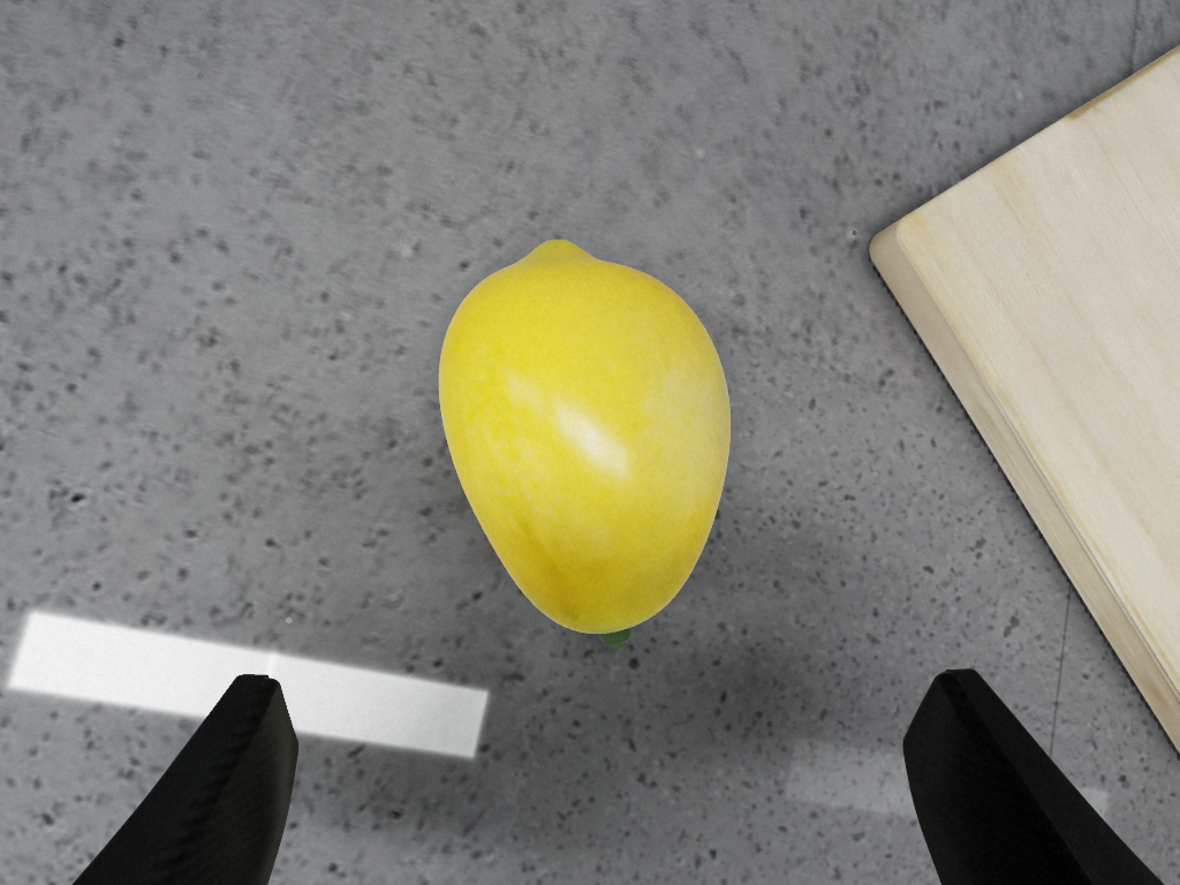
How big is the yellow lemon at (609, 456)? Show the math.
Actual span ~ 7.5 cm
Opposite edges: (496, 271), (686, 580)
Span in the image = sqrt((686 - 496)**2 + (580 - 271)**2) = 363 px
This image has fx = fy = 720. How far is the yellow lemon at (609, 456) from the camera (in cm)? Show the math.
Distance from the camera = focal length * actual span / span in the image = 720 * 7.5 / 363 = 14.9 cm
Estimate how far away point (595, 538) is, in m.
0.141
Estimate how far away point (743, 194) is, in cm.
21.7
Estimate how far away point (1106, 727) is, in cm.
22.6
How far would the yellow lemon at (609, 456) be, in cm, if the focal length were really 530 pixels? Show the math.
Distance from the camera = focal length * actual span / span in the image = 530 * 7.5 / 363 = 11.0 cm
